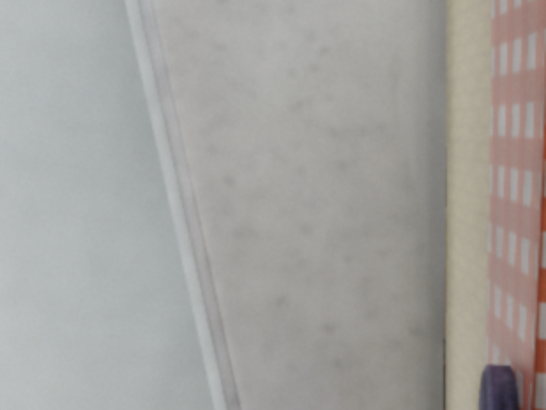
**Question:** what is distance of the spot at x=113, y=188 to the camera
I need it in mm.
**Answer:** 415 millimeters.

**Question:** Range to the spot at x=451, y=156? I need it in mm.
**Answer:** 264 millimeters.

**Question:** depth from camera for the spot at x=280, y=290
I need it in mm.
**Answer:** 267 millimeters.

**Question:** Say the depth of the spot at x=34, y=89. I need it in mm.
**Answer:** 407 millimeters.

